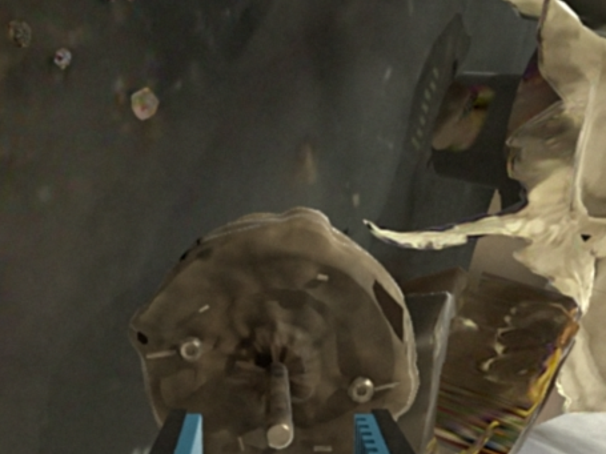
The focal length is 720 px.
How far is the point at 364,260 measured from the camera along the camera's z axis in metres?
0.216

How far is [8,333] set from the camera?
20.0 centimetres

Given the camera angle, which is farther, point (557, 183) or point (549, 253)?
point (549, 253)

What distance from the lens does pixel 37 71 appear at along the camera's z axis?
188mm

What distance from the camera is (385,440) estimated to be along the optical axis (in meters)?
0.138

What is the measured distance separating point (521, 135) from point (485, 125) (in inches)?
1.47

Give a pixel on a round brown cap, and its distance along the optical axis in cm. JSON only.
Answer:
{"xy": [285, 373], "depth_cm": 20.2}

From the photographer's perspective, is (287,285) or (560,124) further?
(560,124)

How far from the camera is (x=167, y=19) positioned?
0.223 m

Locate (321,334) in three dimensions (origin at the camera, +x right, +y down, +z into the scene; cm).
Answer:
(0.5, 3.2, 21.3)

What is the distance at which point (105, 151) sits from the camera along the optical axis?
0.214 metres

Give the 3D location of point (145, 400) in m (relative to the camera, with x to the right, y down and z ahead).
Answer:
(-0.057, 0.063, 0.259)

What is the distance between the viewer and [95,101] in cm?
20.7

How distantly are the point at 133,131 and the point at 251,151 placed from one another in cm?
6.2

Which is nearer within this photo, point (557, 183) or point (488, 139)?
point (557, 183)

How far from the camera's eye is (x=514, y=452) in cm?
42.4

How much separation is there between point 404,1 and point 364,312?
0.190m

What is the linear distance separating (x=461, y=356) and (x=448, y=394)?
22 millimetres
